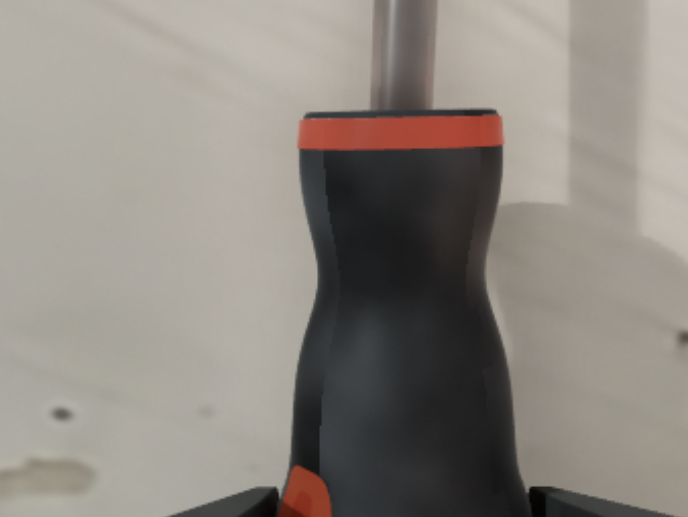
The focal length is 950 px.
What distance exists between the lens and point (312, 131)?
0.09 m

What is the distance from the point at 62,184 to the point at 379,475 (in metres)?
0.06

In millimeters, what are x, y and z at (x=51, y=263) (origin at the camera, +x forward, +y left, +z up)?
(119, 36, -1)

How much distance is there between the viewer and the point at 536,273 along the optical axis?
11.8 centimetres

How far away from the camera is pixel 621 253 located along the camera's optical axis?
11.8 cm

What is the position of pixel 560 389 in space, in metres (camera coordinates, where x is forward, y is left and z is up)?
(0.122, -0.028, -0.017)

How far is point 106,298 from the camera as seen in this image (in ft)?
0.39

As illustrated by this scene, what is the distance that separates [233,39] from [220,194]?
0.71 inches

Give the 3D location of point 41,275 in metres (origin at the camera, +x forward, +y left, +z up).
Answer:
(0.119, 0.038, -0.002)

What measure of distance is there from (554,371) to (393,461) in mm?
43

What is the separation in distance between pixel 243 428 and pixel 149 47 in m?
0.05

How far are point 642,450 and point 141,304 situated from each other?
6.8 cm

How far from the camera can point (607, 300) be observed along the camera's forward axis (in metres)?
0.12

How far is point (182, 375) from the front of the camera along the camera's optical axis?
0.12 meters

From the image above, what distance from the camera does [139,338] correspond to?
0.12m

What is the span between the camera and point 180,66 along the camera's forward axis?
0.374ft

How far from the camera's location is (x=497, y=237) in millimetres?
117

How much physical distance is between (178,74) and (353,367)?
4.7 cm
